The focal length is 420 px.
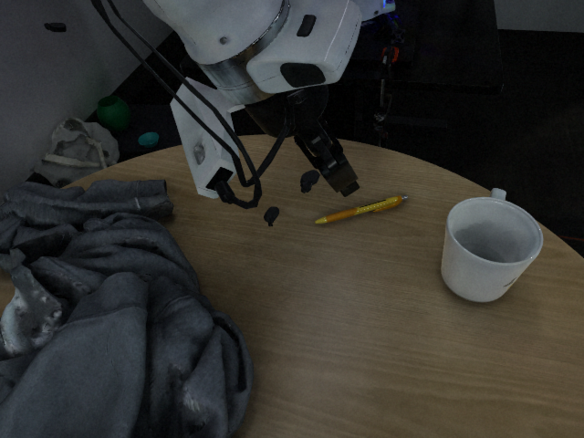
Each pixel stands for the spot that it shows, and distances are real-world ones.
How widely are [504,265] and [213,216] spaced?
0.375 m

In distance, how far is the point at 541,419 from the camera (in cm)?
39.5

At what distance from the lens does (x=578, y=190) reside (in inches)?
62.20

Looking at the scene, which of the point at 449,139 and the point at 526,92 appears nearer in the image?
the point at 449,139

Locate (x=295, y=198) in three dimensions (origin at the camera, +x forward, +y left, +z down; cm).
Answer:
(61.4, -0.5, -3.0)

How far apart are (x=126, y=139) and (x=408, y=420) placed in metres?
1.923

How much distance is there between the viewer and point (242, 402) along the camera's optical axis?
389mm

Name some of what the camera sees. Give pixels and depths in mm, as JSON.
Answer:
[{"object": "yellow pen", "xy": [354, 211], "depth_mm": 576}, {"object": "white mug", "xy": [505, 245], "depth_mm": 485}, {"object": "green pot", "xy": [109, 115], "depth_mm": 1945}]

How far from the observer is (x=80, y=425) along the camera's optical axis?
0.374 meters

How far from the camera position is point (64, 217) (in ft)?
1.821

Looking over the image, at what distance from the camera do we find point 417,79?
2.368ft

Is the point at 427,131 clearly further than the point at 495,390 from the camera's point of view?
Yes

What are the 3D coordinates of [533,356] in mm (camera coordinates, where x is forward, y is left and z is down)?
(436, -251, 143)

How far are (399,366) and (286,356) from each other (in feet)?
0.393

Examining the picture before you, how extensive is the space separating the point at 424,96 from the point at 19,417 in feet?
6.822

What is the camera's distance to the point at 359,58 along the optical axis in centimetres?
76.2

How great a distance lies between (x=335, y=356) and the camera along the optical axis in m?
0.450

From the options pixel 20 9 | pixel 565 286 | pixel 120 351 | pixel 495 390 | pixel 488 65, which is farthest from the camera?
pixel 20 9
